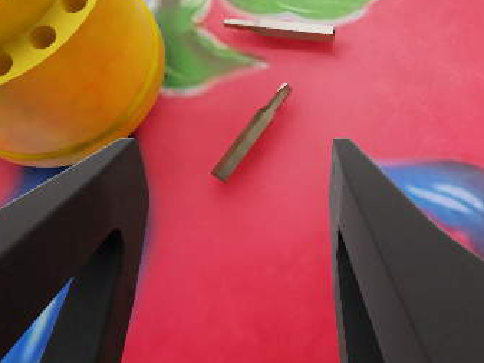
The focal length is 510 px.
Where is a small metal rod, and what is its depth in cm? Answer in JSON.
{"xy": [260, 116], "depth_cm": 11.4}
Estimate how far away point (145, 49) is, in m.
0.11
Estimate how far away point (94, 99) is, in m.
0.10
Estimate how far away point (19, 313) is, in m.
0.05
